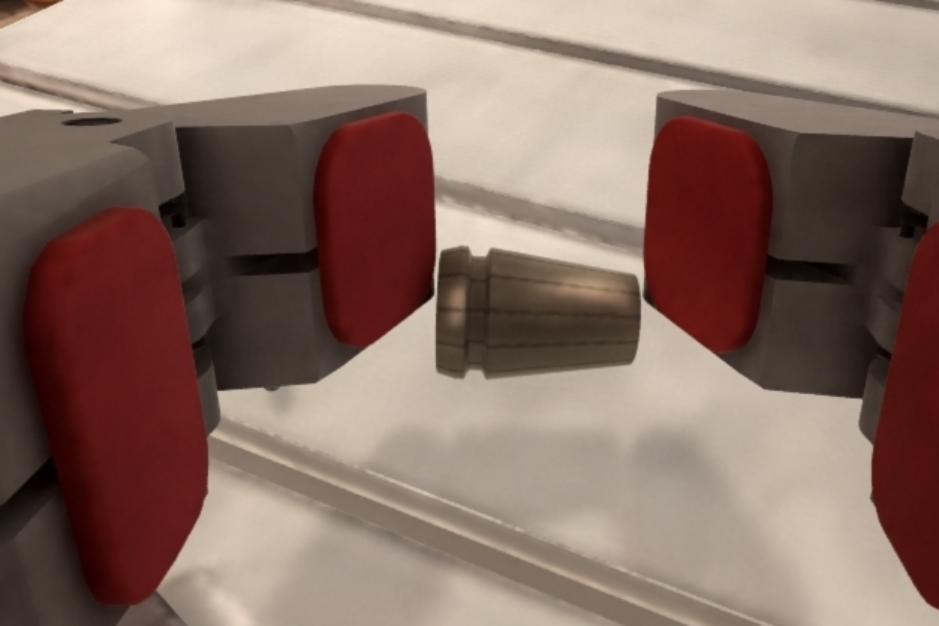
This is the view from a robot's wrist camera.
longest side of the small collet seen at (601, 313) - 3.4 cm.
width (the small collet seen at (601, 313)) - 2.0 cm.
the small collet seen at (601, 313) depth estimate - 13.3 cm.
